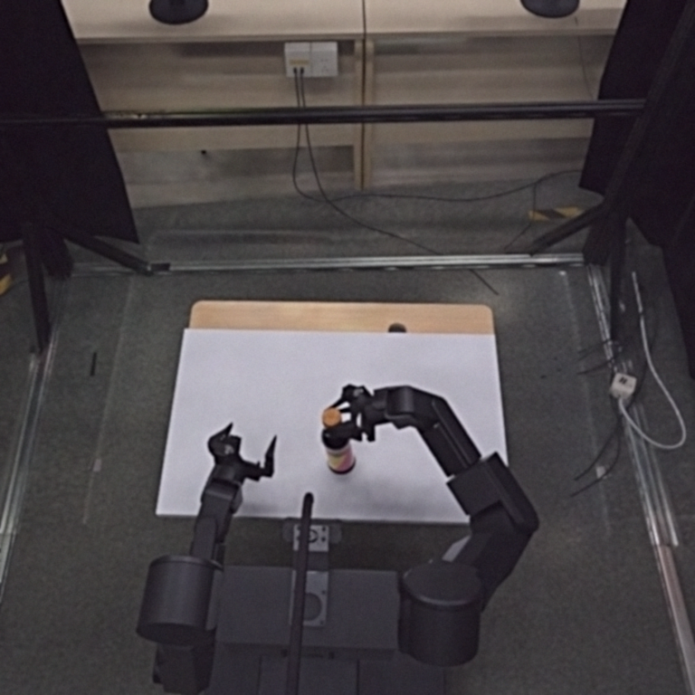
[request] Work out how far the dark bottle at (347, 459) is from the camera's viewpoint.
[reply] ~1.61 m
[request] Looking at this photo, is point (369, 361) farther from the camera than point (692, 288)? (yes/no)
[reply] No
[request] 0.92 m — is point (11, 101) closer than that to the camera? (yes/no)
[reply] No
